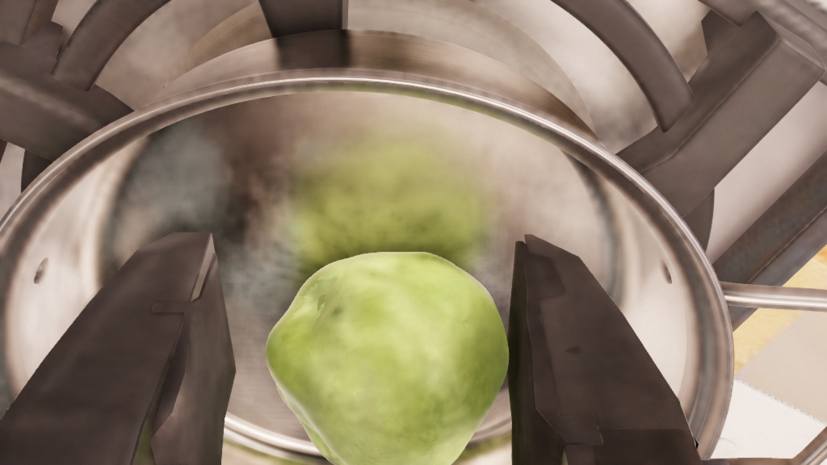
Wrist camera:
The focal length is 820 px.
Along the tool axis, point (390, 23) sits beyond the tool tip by 3 cm.
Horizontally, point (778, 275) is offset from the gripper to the right.
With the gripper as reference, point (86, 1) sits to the left.
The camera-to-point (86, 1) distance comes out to 13 cm.
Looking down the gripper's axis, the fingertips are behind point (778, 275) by 2 cm.
